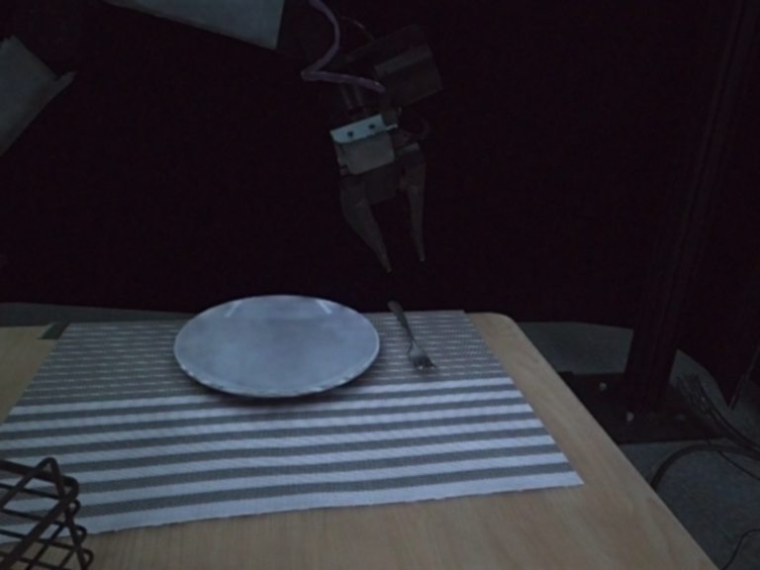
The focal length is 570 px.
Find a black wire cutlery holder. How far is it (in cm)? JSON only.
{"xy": [74, 487], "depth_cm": 25.4}
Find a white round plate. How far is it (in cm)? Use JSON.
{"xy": [320, 332], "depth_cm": 63.0}
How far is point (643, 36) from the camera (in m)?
1.335
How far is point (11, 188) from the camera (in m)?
1.421
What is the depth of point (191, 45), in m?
1.277
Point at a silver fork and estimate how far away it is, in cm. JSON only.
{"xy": [422, 355], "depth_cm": 59.9}
